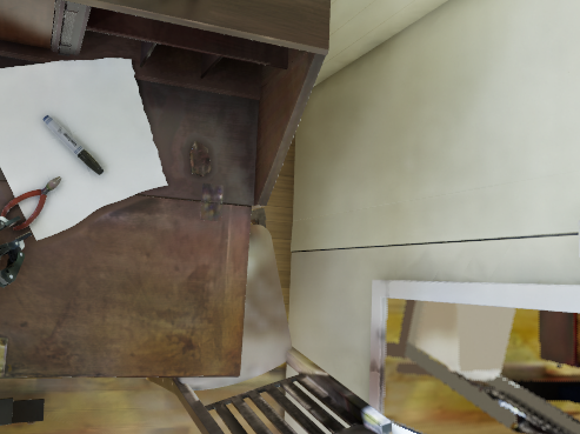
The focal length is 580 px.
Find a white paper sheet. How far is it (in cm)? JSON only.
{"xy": [115, 111], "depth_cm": 106.7}
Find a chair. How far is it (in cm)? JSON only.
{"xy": [351, 408], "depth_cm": 121.7}
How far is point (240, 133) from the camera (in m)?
1.153
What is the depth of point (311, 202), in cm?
193.8
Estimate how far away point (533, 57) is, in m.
1.098
